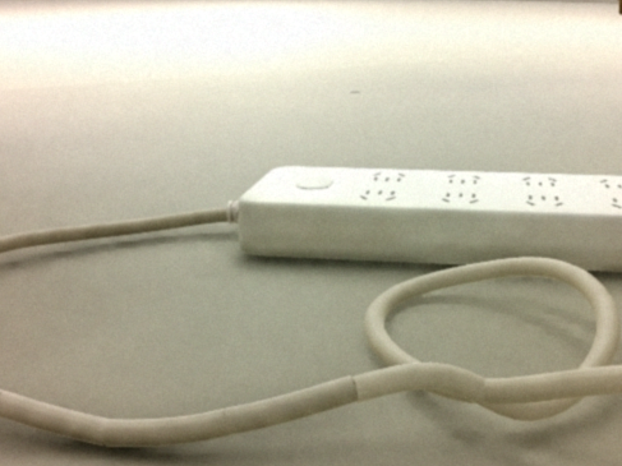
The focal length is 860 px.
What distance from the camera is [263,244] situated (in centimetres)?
44.0

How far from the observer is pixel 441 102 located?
99.4cm

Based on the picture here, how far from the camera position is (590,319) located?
36.1 cm

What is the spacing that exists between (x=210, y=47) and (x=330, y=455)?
1612 millimetres

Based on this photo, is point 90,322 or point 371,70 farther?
point 371,70

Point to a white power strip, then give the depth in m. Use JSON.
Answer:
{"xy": [339, 227], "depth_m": 0.431}

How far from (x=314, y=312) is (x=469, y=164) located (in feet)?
1.080

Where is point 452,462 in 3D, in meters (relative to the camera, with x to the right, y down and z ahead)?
(0.042, 0.069, 0.256)

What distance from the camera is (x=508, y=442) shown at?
10.49 inches

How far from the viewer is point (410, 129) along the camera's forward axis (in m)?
0.820

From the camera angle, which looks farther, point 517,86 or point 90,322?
point 517,86

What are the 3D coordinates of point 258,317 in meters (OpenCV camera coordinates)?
(-0.022, 0.036, 0.369)

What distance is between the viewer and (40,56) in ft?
5.277

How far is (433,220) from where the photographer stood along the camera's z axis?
1.383 ft

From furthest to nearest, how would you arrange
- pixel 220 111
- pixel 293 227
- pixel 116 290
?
pixel 220 111 > pixel 293 227 > pixel 116 290

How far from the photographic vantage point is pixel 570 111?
922 mm

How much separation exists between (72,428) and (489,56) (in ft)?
4.629

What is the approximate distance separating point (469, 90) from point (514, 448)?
0.889m

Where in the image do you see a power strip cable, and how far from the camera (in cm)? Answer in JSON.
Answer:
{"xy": [515, 401], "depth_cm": 25.7}
